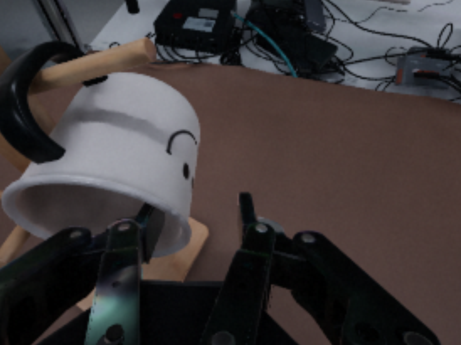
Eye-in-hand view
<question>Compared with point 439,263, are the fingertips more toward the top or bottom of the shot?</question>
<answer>top</answer>
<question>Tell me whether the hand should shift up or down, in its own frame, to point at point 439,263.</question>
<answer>down</answer>
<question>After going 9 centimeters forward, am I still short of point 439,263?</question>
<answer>yep</answer>
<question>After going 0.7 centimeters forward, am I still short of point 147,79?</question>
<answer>yep</answer>
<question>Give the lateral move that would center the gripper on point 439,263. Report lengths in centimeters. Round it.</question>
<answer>31 centimeters to the right</answer>
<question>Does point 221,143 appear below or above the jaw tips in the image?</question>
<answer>above</answer>
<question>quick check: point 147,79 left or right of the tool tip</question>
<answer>left</answer>
